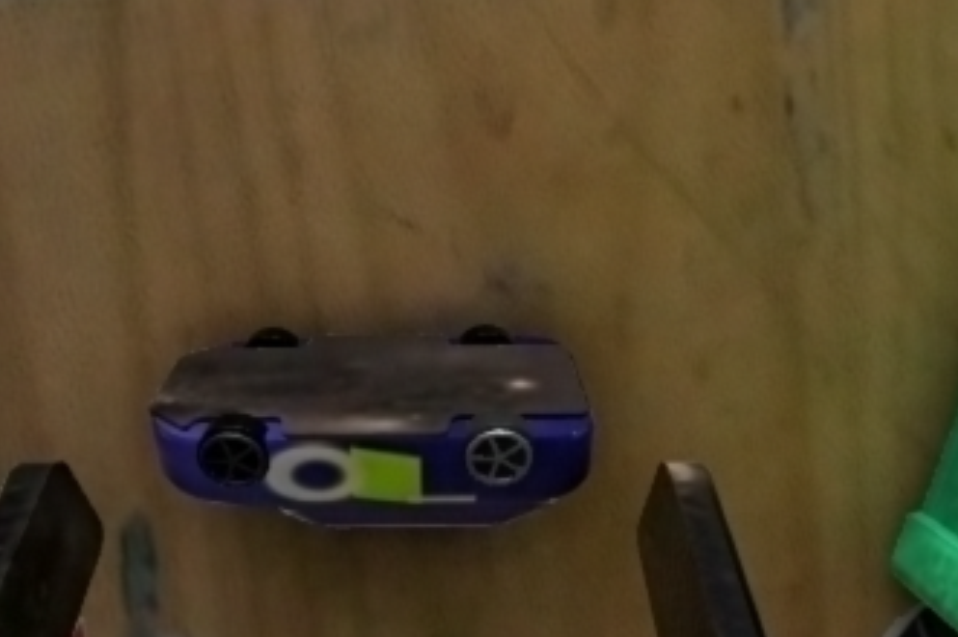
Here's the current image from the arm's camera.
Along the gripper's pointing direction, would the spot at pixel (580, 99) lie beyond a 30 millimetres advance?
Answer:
Yes.
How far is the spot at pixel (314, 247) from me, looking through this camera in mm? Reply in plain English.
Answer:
The depth of the spot at pixel (314, 247) is 140 millimetres.
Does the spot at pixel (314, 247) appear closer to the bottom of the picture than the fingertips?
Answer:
No.
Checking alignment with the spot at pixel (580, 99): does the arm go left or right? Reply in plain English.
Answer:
From the hand's current position, the spot at pixel (580, 99) is to the right.
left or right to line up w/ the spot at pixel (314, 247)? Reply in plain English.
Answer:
Compared with the jaws, the spot at pixel (314, 247) is off to the left.
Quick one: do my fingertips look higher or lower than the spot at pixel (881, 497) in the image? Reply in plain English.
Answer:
In the image, the fingertips appear higher than the spot at pixel (881, 497).
